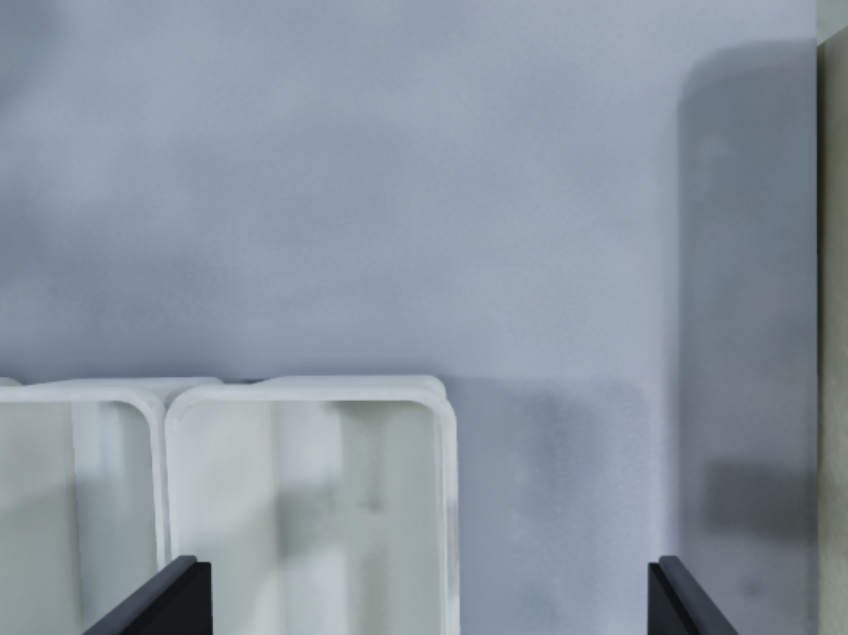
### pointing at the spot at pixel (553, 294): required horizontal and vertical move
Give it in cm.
Just 4.0 centimetres right and 6.5 centimetres up.

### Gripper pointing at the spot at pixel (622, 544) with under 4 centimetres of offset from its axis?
no

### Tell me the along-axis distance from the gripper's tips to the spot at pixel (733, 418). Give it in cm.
12.4 centimetres in the pointing direction.

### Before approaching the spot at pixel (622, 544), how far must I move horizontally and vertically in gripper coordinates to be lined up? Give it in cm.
The gripper should go 7.0 centimetres right and 4.3 centimetres down.

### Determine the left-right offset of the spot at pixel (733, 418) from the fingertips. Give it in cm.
For the spot at pixel (733, 418): 11.6 centimetres right.

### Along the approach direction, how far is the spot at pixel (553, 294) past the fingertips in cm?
About 12.4 centimetres along the axis.

